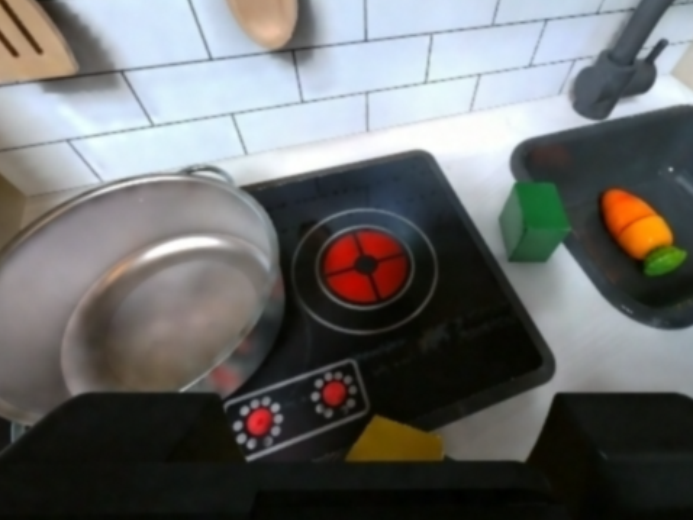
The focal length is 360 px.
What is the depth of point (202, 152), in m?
0.262
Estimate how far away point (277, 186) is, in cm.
25.6
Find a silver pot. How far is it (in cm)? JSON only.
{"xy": [31, 348], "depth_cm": 16.0}
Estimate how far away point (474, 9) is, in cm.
25.1
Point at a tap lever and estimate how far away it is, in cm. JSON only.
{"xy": [650, 80], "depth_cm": 31.3}
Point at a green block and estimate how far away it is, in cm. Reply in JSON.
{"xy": [540, 219], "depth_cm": 21.0}
